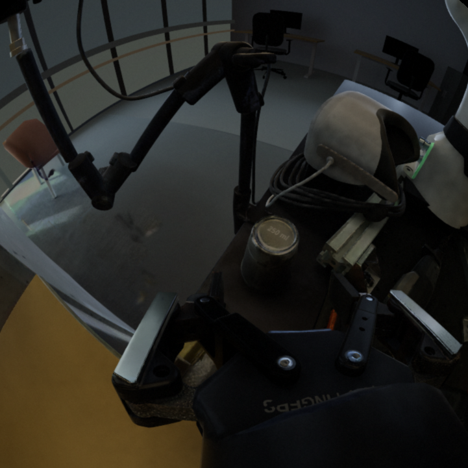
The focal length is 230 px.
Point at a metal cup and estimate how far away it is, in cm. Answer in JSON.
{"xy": [271, 248], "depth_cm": 21.6}
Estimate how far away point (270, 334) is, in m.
0.09
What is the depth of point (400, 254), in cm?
28.1
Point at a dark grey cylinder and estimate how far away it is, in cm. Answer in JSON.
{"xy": [413, 281], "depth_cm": 21.9}
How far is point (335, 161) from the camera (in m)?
0.24
